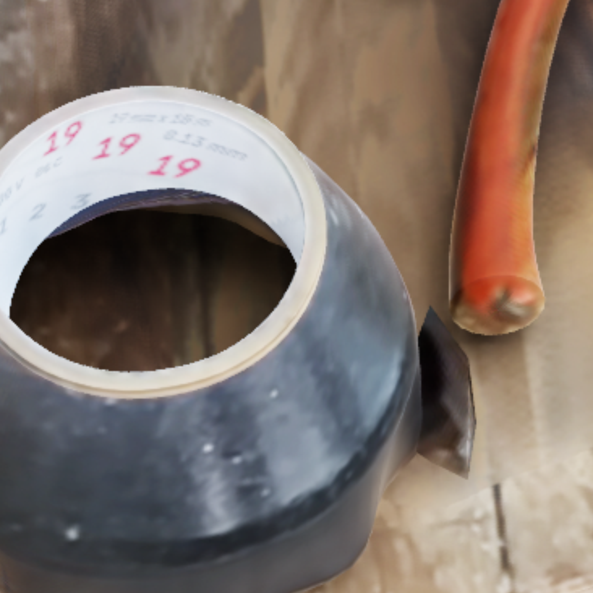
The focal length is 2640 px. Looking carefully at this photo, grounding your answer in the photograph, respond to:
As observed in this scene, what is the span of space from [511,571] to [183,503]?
5.8 centimetres

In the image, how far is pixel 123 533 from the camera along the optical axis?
370mm

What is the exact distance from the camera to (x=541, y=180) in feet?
1.441

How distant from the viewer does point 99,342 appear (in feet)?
1.394

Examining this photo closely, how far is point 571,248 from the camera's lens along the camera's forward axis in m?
0.431

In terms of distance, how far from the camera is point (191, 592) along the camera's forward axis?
1.242 feet

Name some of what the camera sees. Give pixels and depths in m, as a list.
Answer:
- black tape roll (83, 449): 0.366 m
- orange handled pliers (501, 277): 0.409 m

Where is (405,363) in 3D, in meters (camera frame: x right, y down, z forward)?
(0.016, 0.010, 0.389)

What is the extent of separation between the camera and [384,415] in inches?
15.10

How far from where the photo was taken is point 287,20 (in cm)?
46.1

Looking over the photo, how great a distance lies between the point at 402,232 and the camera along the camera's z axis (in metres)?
0.435

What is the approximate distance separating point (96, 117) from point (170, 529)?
0.062 meters

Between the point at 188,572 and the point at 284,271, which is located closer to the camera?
the point at 188,572

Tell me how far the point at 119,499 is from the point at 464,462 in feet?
0.205

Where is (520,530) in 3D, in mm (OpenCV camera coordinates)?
(34, 36, 402)

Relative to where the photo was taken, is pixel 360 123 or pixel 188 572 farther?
pixel 360 123

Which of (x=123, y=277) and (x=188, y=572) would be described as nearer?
(x=188, y=572)

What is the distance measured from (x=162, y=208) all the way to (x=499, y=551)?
0.271ft
